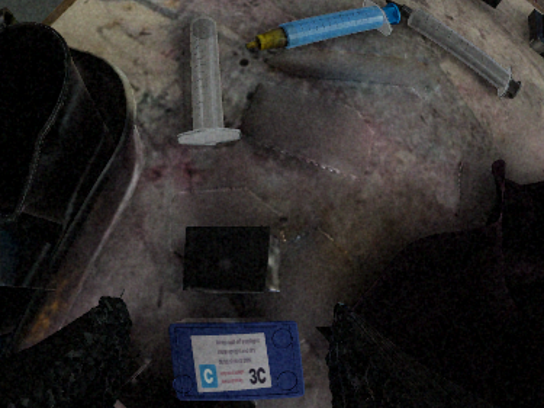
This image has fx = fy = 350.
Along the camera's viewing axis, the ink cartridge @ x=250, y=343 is 0.111m out.
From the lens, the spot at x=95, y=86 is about 0.143m away.
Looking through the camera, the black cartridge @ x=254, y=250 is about 0.132m away.
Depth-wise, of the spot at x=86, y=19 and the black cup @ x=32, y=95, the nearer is the black cup @ x=32, y=95.
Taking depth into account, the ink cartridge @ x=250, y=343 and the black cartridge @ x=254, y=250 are 0.036m apart.
